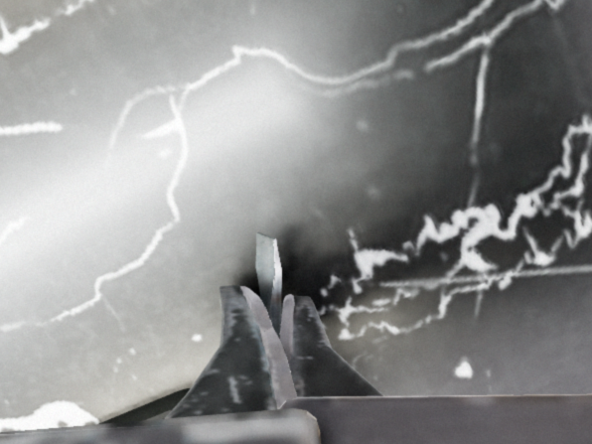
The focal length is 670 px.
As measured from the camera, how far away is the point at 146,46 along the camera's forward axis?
0.436 feet

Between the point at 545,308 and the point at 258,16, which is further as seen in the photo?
the point at 545,308

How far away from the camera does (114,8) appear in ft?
0.428

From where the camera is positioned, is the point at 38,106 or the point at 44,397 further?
the point at 44,397

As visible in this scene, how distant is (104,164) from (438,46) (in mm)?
72

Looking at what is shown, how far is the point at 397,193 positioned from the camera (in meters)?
0.145

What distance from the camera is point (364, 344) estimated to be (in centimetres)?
15.8

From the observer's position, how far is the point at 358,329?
6.15 inches

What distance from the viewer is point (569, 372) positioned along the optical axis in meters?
0.162

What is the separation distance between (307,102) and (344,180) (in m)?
0.018

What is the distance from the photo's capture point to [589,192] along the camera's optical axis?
0.478 ft

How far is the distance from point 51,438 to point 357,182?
0.118 meters

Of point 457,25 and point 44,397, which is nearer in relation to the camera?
point 457,25

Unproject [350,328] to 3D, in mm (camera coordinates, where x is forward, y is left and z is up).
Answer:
(156, -13, -25)

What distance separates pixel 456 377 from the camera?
6.36 inches

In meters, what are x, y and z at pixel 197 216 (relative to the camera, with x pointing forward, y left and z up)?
(0.146, 0.021, 0.001)

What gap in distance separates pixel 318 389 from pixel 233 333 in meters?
0.025

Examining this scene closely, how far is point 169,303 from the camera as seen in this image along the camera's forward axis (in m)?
0.153

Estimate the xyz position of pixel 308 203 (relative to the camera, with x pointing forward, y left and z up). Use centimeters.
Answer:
(14.5, -0.3, 0.4)

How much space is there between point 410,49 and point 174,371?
0.090m
